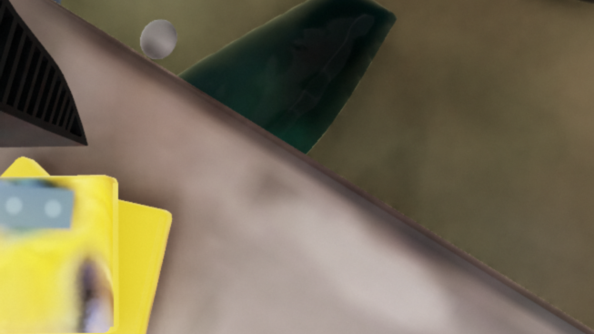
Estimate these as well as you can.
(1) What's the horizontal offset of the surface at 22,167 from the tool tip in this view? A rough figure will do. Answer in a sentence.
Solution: The side-to-side move that centers the gripper on the surface at 22,167 is 2 centimeters to the left.
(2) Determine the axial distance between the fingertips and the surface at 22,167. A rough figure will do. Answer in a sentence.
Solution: Ignoring sideways offset, the surface at 22,167 is ahead of the fingertips along the approach axis by 2 centimeters.
